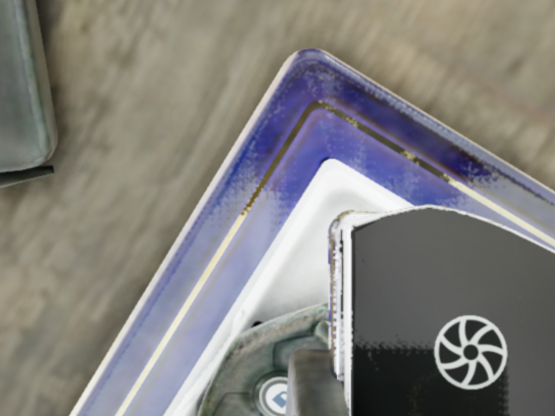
Find the real distance, not the image one, between point (x=257, y=127) and point (x=454, y=305). [inches] A rough figure will do.
3 in

I want to know how far point (x=203, y=399) is from point (x=123, y=332). [inches] A rough figure will do.
1 in

For this image, determine the depth of point (x=123, y=332). [inches] A rough figure will do.
10 in

I need the actual distance from point (x=241, y=244) to point (x=504, y=314), not the on-screen one. [inches] A rough figure will do.
4 in

What depth would a depth sensor at the camera report for point (x=154, y=126)? [inches] A rough figure will do.
10 in

